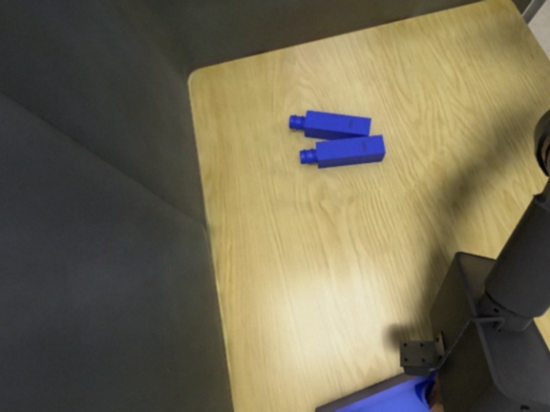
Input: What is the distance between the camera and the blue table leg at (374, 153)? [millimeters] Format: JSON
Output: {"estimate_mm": 384}
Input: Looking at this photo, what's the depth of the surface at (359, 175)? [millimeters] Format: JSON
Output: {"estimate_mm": 409}
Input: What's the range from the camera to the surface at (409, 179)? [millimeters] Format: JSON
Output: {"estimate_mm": 393}
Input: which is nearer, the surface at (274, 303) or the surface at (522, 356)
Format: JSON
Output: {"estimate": "surface at (522, 356)"}
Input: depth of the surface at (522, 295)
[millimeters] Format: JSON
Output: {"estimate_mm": 170}
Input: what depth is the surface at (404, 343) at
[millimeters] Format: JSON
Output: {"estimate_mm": 269}
